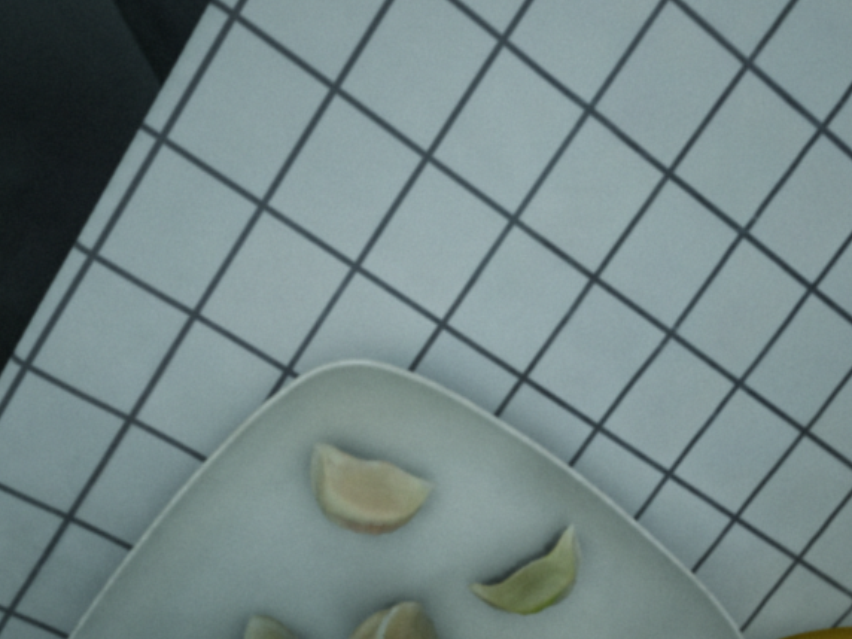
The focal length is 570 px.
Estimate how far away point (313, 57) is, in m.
0.195
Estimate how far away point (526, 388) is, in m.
0.228
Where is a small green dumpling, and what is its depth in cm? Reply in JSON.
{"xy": [539, 581], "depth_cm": 22.4}
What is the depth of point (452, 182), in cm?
20.9
